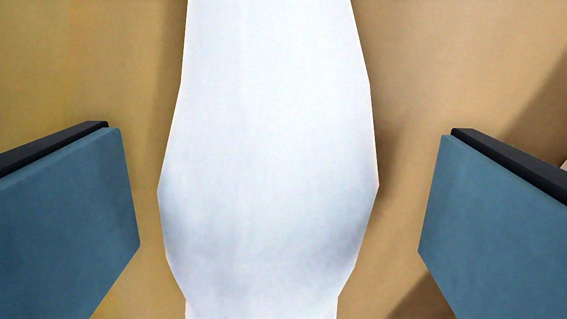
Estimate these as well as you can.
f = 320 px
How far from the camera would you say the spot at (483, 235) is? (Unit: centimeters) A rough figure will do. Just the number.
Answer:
5
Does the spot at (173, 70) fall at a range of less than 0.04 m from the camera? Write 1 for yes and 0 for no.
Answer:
0
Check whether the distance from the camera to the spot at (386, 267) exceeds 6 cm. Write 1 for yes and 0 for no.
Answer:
1
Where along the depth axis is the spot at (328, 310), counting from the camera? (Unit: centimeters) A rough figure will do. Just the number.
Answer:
7
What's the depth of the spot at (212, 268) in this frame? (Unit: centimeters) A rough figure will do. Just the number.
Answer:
5
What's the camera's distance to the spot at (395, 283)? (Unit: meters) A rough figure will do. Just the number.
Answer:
0.10
